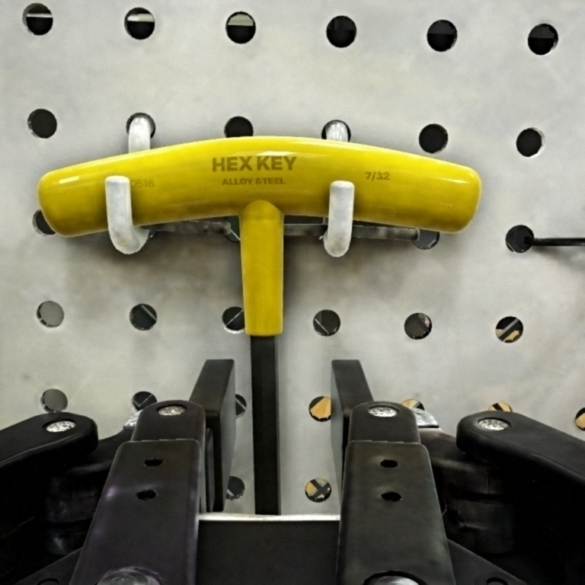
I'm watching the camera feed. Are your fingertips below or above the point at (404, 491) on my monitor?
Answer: above
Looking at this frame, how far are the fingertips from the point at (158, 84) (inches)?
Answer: 3.4 in
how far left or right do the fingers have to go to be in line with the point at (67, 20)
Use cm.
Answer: 5.4 cm to the left
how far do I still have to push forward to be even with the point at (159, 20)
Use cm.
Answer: 1.7 cm
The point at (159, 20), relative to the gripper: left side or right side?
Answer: left
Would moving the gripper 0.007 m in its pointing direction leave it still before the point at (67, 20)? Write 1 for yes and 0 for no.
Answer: 1
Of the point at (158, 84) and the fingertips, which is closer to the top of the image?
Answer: the point at (158, 84)
